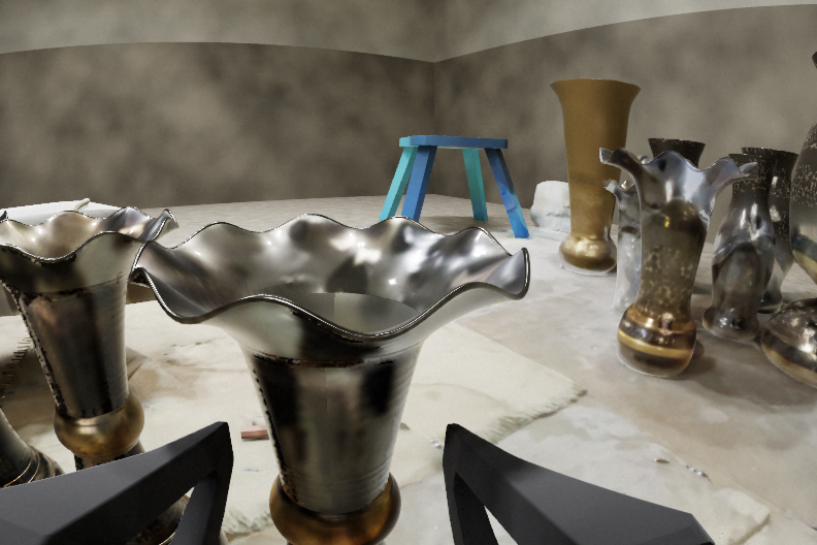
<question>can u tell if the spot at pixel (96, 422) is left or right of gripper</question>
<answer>left</answer>
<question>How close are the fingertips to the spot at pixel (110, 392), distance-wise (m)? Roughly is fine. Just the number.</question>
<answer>0.10</answer>
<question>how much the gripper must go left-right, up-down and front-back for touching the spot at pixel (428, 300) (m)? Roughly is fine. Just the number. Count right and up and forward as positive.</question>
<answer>[0.03, 0.03, 0.02]</answer>
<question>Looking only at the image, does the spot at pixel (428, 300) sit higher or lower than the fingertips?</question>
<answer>higher</answer>
